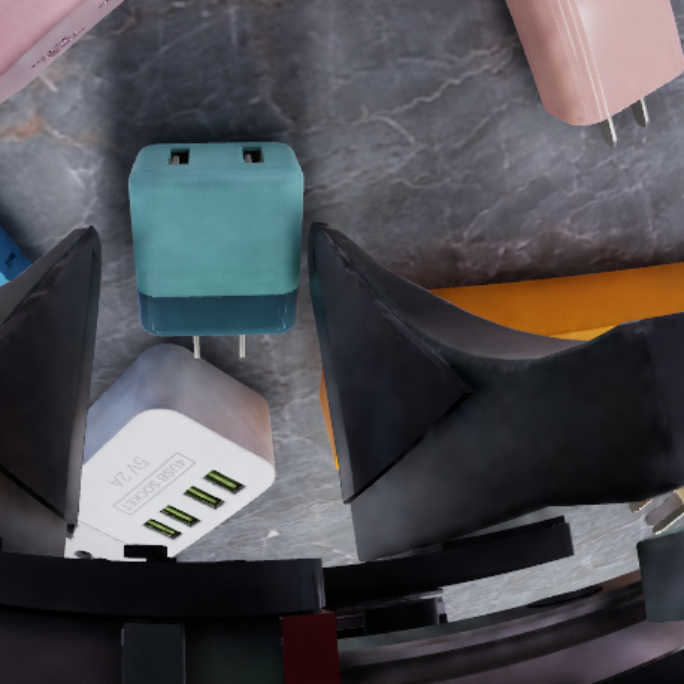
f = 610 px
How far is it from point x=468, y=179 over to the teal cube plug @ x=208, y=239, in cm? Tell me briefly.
Straight line: 7.9 cm.

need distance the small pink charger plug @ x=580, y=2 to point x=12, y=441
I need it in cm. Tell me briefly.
14.6 cm or so.

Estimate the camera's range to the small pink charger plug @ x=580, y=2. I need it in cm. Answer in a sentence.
The small pink charger plug @ x=580, y=2 sits about 12.0 cm away.

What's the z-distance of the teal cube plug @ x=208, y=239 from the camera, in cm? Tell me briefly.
Close to 13.6 cm.

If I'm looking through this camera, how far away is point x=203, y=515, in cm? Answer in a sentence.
The camera is 18.7 cm from point x=203, y=515.

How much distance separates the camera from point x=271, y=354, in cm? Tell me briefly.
19.2 cm, roughly.

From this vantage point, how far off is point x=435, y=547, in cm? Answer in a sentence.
It's roughly 8.5 cm from the lens.

